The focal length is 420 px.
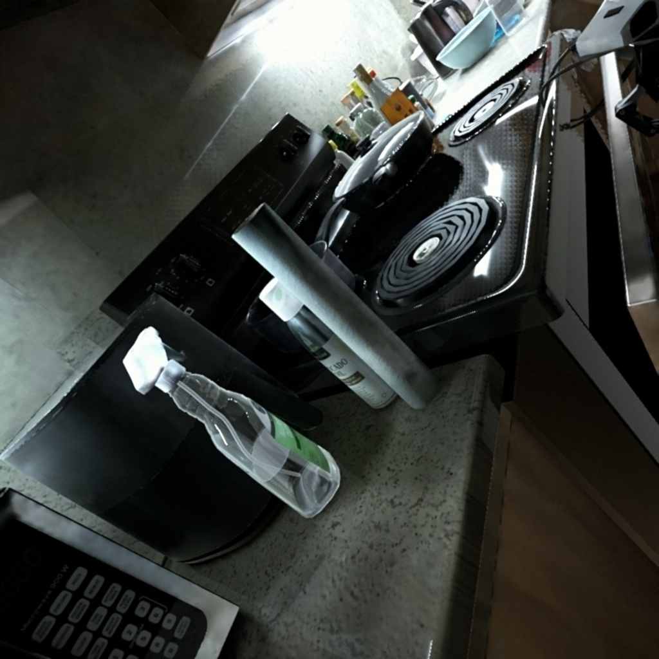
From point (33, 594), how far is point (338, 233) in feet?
2.856

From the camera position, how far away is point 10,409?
647 mm

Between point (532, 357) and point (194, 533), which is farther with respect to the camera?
point (194, 533)

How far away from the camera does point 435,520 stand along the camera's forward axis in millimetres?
359

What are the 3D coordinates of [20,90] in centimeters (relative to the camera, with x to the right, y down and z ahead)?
(-58.7, -45.4, 79.6)

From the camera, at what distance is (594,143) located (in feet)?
2.924

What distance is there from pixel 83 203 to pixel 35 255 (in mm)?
146

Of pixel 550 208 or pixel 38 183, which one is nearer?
pixel 550 208

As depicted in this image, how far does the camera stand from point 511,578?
1.389 ft

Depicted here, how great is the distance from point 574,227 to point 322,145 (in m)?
0.781

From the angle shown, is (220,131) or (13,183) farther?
(220,131)

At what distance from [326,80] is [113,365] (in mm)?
1391

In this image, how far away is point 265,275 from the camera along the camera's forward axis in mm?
913

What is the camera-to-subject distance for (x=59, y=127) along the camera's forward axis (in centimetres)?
82.4

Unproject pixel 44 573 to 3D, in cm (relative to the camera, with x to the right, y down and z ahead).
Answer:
(-23.0, 19.7, 33.8)

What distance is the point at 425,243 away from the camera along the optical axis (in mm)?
613

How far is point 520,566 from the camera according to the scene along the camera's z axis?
43.8 cm
